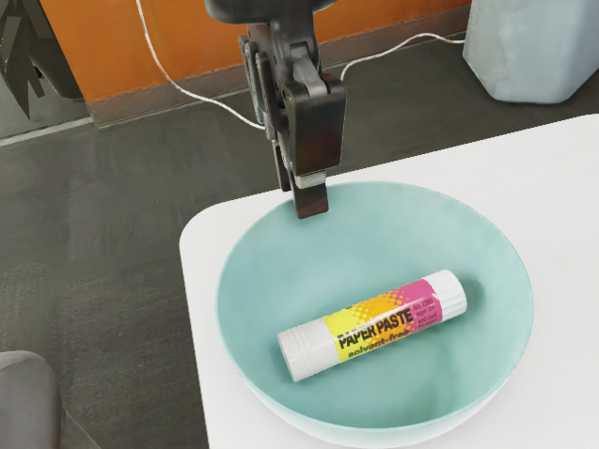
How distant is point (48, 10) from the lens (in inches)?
57.99

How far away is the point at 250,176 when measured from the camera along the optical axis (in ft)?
4.83

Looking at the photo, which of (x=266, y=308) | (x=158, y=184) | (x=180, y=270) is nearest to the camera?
(x=266, y=308)

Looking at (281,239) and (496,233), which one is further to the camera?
(281,239)

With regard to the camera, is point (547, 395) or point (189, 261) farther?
point (189, 261)

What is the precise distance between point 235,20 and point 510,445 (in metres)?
0.27

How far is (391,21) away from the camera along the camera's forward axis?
5.981 ft

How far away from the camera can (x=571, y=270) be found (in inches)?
14.41

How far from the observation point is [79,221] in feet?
4.65

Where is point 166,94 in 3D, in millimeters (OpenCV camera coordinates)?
(-437, -429, 1739)

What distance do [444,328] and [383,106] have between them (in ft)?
4.55

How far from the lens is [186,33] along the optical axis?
1.63 meters

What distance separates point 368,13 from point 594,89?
748mm

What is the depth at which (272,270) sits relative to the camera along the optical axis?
1.163ft

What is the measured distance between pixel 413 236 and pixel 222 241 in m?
0.15

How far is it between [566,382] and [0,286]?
1.31 meters

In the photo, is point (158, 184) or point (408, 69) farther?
point (408, 69)

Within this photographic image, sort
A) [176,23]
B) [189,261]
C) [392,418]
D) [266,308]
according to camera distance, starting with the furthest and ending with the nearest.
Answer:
[176,23], [189,261], [266,308], [392,418]

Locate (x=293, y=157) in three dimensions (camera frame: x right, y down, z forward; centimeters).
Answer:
(-0.3, -3.6, 28.5)

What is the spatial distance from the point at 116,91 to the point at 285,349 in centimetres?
157.9

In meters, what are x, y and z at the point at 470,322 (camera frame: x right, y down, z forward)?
(0.107, 0.061, 0.329)

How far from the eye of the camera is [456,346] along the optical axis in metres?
0.33

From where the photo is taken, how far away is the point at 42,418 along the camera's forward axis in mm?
579
